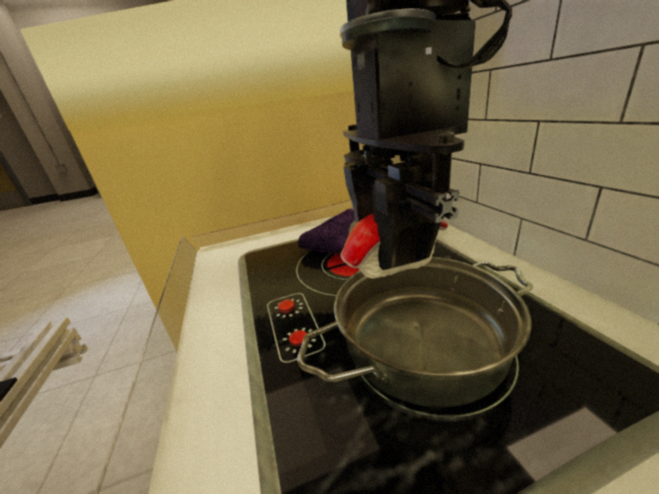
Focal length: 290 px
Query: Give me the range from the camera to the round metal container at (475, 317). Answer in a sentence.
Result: The round metal container at (475, 317) is at a depth of 19 centimetres.
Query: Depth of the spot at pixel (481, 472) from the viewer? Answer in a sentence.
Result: The distance between the camera and the spot at pixel (481, 472) comes out to 11 centimetres.
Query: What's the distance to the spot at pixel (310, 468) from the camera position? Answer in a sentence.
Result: The camera is separated from the spot at pixel (310, 468) by 12 centimetres.
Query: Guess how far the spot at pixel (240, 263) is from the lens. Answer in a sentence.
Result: The range from the camera to the spot at pixel (240, 263) is 30 centimetres.
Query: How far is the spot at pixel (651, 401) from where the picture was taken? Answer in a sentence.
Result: The camera is separated from the spot at pixel (651, 401) by 13 centimetres.
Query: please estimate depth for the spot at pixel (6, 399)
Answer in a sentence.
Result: Measured from the camera, the spot at pixel (6, 399) is 19 centimetres away.
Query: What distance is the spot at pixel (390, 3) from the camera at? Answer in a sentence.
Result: The camera sees the spot at pixel (390, 3) at a depth of 11 centimetres.
